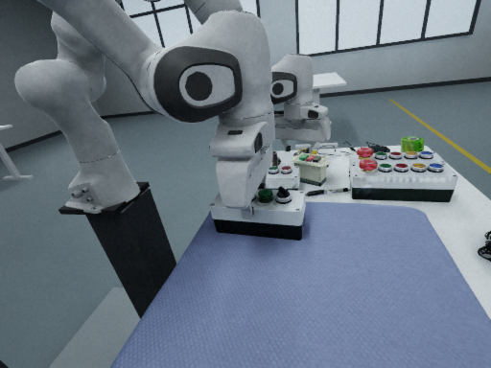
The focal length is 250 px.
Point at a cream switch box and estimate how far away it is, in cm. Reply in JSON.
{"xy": [318, 167], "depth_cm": 65.3}
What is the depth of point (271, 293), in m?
0.349
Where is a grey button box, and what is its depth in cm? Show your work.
Location: (387, 185)
Edge pixels: (403, 201), (404, 164)
Size in the image = sqrt((404 - 403)^2 + (201 - 164)^2) = 37 px
Real size: about 8.6 cm
Depth = focal length * real size / size in the image = 250 * 8.6 / 37 = 58.1 cm
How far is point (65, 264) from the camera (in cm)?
171.7
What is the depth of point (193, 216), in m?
2.050
